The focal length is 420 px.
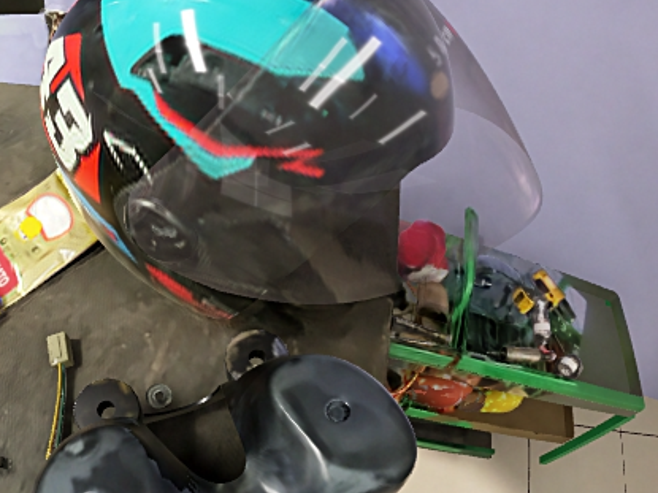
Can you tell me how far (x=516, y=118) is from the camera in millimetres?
978

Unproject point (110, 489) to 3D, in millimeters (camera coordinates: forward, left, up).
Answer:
(125, 79, -91)

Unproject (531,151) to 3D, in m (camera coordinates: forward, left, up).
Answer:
(1.027, -0.544, 0.253)

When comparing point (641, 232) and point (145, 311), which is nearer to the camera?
point (145, 311)

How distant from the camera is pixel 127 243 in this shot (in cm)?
21.1

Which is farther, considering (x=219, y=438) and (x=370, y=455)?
(x=219, y=438)

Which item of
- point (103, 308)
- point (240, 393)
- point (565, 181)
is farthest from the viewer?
point (565, 181)

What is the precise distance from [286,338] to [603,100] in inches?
40.21

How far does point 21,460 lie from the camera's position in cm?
18.2

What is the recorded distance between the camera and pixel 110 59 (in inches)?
6.14

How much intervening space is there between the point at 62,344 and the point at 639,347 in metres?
1.919

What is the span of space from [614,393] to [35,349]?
1215 mm

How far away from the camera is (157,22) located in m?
0.150

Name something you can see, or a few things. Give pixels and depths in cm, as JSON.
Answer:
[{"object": "black plastic cover", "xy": [316, 473], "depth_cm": 15.6}, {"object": "black teal helmet", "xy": [252, 102], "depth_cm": 14.6}]

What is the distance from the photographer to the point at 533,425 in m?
1.266

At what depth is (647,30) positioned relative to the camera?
0.712 meters

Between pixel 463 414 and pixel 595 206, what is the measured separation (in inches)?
29.67

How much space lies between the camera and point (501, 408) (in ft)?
3.962
